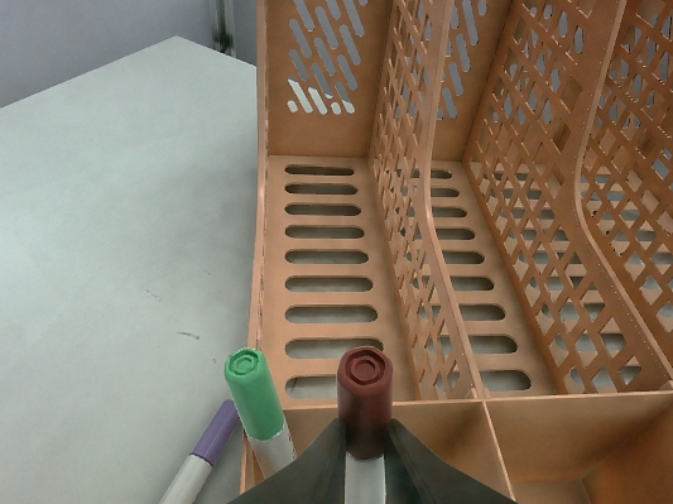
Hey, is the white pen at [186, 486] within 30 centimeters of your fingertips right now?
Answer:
Yes.
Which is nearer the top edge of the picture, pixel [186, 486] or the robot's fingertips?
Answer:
The robot's fingertips.
